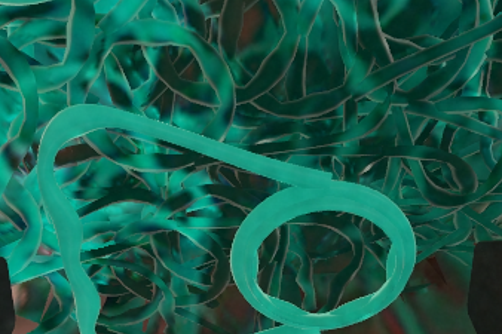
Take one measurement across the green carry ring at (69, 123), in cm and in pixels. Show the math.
Physical span ≈ 5.0 cm
Edges: (61, 254), (345, 182)
Span in the image = sqrt((345 - 61)^2 + (254 - 182)^2) = 293 px
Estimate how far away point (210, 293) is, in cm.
13.0
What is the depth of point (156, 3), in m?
0.094
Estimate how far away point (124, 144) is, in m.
0.124
